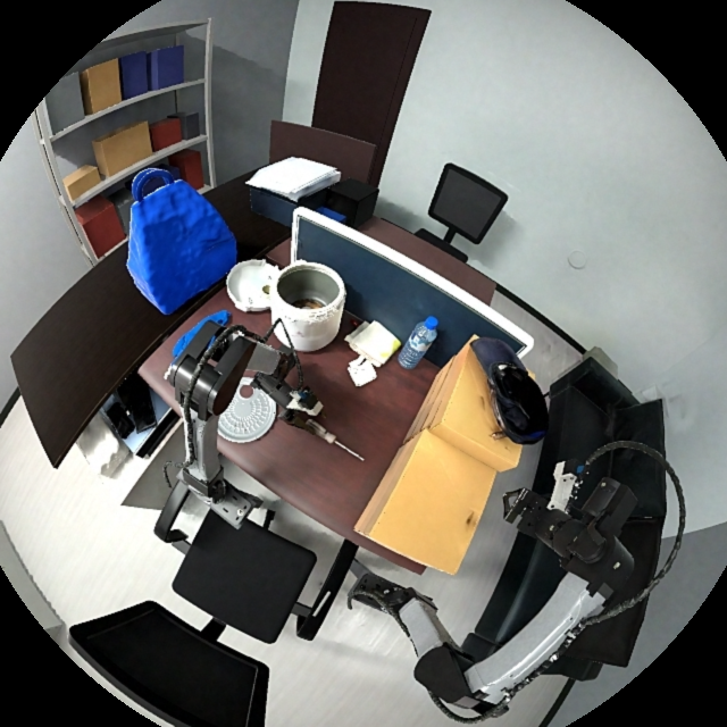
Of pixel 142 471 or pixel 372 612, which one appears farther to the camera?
pixel 372 612

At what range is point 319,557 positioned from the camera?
116.1 cm

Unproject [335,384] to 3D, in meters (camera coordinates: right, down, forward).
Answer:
(-0.081, 0.061, 0.828)

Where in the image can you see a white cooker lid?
(247, 276)

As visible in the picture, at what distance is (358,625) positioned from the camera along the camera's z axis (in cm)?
99.9

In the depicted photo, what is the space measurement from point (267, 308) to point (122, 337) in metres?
0.529

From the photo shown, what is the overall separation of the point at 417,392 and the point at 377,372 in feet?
0.454

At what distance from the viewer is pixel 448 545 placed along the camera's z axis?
48.5 cm

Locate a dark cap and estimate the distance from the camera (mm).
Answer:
(507, 374), 646 mm

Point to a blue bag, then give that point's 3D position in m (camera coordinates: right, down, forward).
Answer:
(178, 265), at (-0.564, -0.300, 0.714)

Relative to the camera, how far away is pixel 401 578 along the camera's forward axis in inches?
45.89

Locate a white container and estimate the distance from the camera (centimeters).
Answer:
[314,293], 88.4 centimeters

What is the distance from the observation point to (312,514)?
25.16 inches

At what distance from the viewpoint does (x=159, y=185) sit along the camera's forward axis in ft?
4.109

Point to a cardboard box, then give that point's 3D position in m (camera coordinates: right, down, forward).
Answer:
(419, 501), at (0.113, 0.278, 0.525)

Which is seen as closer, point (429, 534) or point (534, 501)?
point (534, 501)

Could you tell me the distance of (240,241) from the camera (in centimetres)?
102.4

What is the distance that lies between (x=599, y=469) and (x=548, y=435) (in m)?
0.427

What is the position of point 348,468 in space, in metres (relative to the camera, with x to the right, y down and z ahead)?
(-0.040, 0.274, 0.714)

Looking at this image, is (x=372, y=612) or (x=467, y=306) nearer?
(x=467, y=306)

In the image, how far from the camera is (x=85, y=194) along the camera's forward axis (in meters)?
0.807

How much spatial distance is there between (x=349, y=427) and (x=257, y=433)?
9.85 inches
